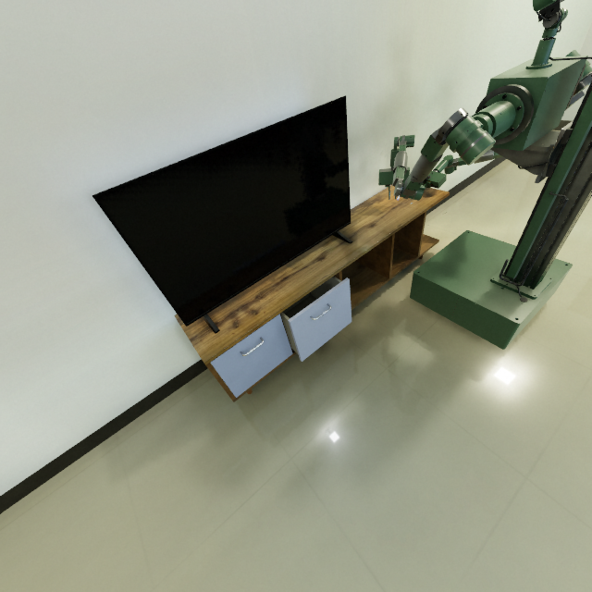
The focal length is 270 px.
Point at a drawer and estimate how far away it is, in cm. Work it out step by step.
Pixel: (252, 359)
Edges: (223, 380), (286, 334)
Span in the image = sqrt((286 - 223)^2 + (380 - 334)^2) = 78 px
Real span ≈ 33.6 cm
Distance = focal length * real span / span in the image = 270 * 33.6 / 78 = 116.3 cm
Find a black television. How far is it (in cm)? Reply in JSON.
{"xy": [199, 211], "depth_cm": 94.0}
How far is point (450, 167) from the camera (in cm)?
163.9
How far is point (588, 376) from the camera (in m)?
1.181
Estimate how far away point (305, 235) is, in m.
1.306
